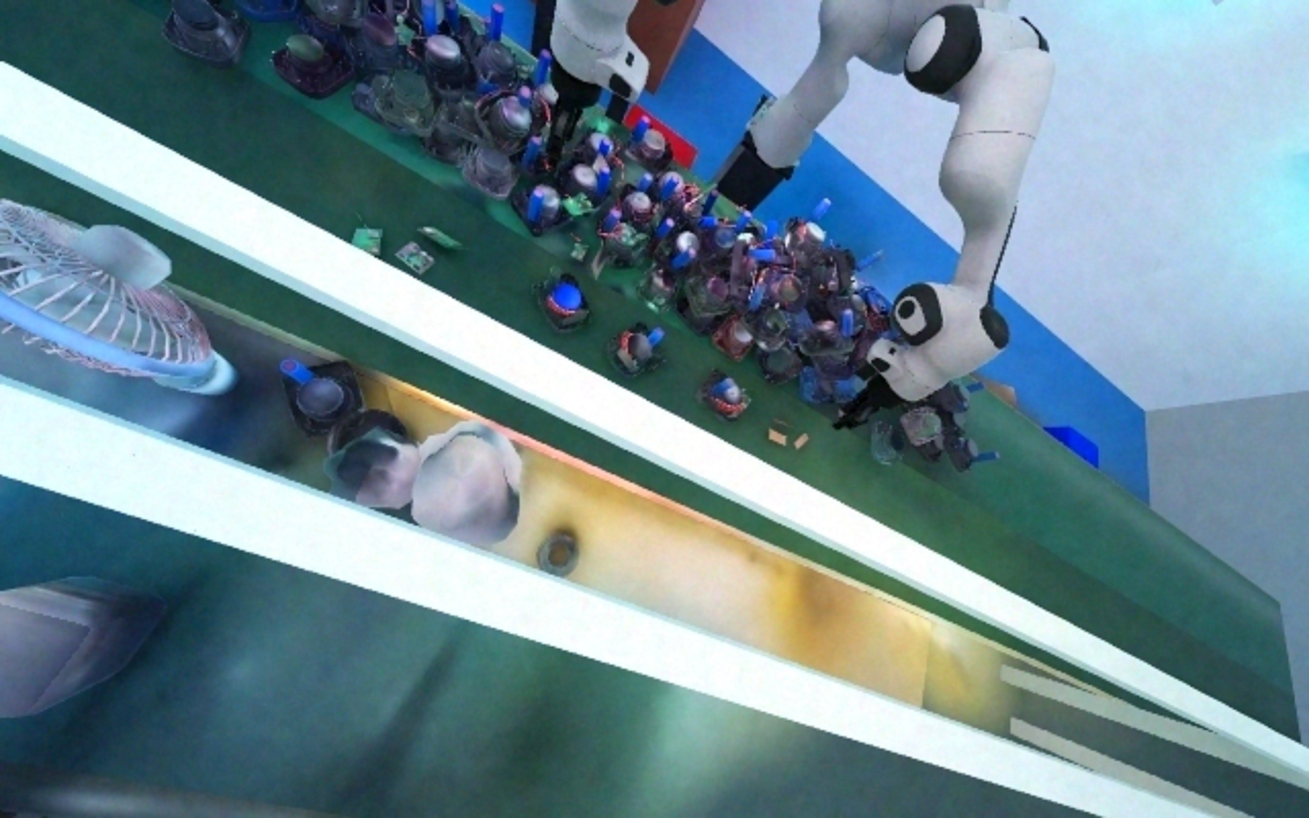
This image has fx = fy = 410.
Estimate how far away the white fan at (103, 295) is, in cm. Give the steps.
Real size ≈ 15.4 cm
Endpoints: (87, 365), (119, 227)
Size in pixels = √((119 - 87)² + (365 - 227)²) = 142 px
Distance = focal length · real size / size in pixels = 410 · 15.4 / 142 = 44.5 cm
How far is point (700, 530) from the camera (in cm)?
85.3
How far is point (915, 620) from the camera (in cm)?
103.8
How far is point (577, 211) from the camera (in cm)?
81.2
